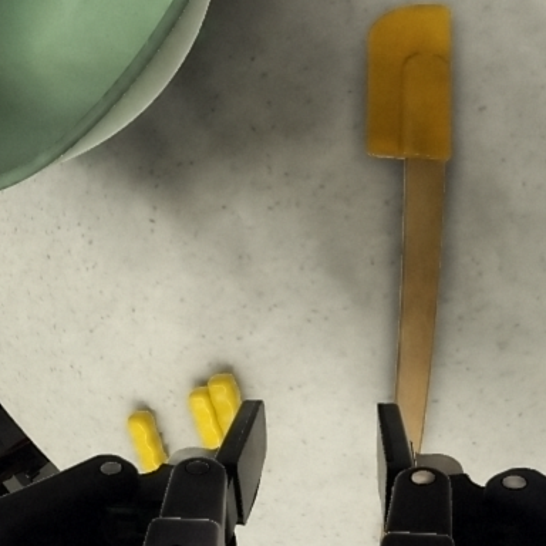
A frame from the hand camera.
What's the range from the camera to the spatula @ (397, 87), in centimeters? Around 16.0 centimeters.
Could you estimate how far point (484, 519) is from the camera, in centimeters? Around 7.1 centimeters.
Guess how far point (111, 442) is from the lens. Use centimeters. Around 21.7 centimeters.
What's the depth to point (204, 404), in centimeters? Around 19.0 centimeters.
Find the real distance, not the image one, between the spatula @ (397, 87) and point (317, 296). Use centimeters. Around 9.5 centimeters.
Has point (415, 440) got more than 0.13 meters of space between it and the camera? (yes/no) Yes.
